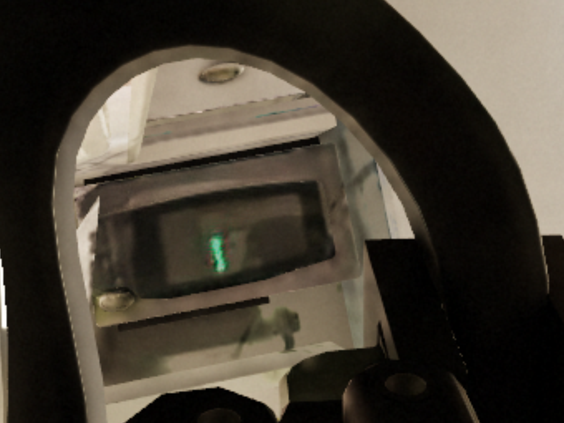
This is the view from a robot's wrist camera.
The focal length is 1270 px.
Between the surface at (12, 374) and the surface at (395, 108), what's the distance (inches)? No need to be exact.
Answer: Looks like 2 inches.
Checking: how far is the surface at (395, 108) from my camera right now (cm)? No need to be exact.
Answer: It's 15 centimeters away.
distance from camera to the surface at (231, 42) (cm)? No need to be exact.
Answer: The camera is 15 centimeters from the surface at (231, 42).
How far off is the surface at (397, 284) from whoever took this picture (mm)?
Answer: 152 millimeters.
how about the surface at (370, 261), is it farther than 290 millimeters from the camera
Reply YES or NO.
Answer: NO
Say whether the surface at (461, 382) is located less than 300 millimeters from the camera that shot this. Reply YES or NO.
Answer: YES
